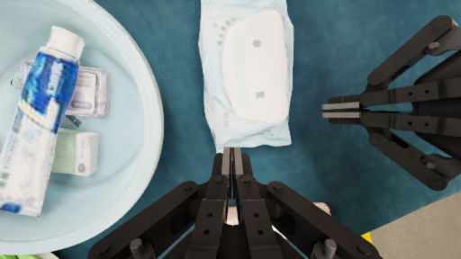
how much to move the arm left or right and up or down so it lines up with the spot at pixel <27, 4>
Answer in millimeters. Answer in a sentence.
Move 191 millimetres to the left and 115 millimetres up to align with the spot at pixel <27, 4>.
Tell me if the tool tip is pointed at the spot at pixel <262, 120> with no more than 50 millimetres of miss.
Yes
Along the approach direction, how far is the spot at pixel <274, 3> past the fingertips (millimeters)? Answer in a sentence.
It's 152 millimetres.
gripper to the spot at pixel <274, 3>: go left or go right? Tell me briefly.
My answer: right.
Approach-axis distance from fingertips to the spot at pixel <27, 4>, please. Answer in millimeters. Tell me briefly.
Still 88 millimetres.
